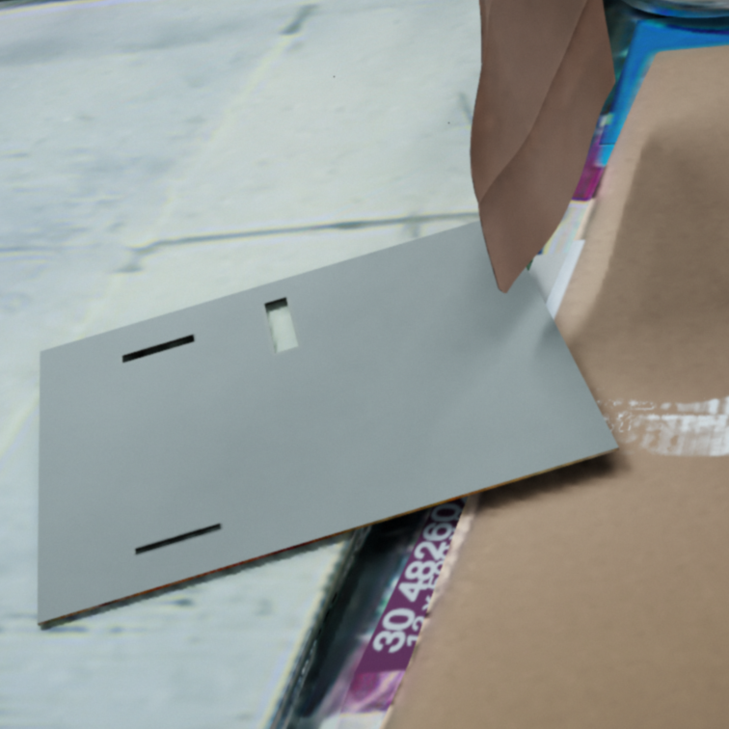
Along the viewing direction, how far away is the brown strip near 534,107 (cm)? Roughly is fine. 71 cm.
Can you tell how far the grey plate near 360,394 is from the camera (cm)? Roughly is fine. 69 cm.
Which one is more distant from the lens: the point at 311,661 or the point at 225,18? The point at 225,18.
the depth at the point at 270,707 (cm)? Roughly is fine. 56 cm.
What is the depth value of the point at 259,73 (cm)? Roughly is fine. 100 cm.
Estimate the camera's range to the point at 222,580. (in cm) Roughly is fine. 62 cm.
